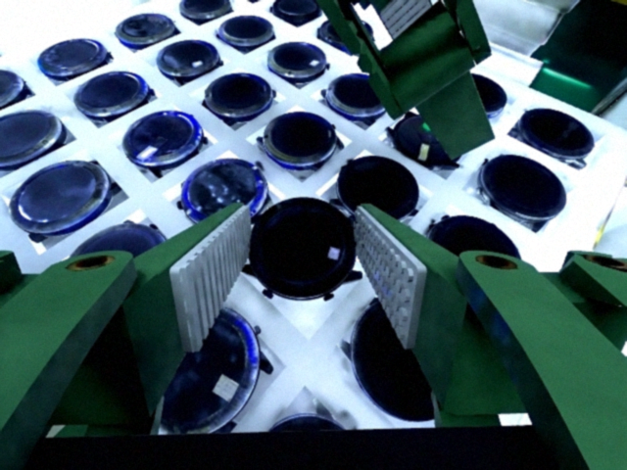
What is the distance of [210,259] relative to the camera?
6.7 centimetres

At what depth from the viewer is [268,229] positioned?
4.70 inches

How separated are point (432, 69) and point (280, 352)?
0.123 m

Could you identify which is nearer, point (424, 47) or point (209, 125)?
point (424, 47)

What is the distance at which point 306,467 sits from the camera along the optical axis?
1.9 centimetres

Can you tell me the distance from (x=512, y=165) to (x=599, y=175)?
0.058 meters

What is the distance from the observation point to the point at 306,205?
12.5 centimetres

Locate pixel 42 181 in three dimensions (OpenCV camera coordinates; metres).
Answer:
(-0.158, -0.031, 0.149)

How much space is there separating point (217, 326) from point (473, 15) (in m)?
0.143

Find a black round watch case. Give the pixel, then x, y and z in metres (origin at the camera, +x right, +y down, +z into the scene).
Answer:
(294, 255), at (-0.009, 0.009, 0.114)

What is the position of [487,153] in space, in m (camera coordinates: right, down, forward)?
(0.119, -0.056, 0.175)

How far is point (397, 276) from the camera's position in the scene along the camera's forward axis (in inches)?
2.59

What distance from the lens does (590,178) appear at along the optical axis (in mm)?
166

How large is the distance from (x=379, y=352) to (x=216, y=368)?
7.1 cm

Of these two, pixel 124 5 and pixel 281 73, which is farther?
pixel 124 5

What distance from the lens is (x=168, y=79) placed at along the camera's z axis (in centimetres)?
20.1

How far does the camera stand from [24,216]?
13.8cm

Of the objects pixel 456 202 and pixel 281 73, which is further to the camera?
pixel 281 73
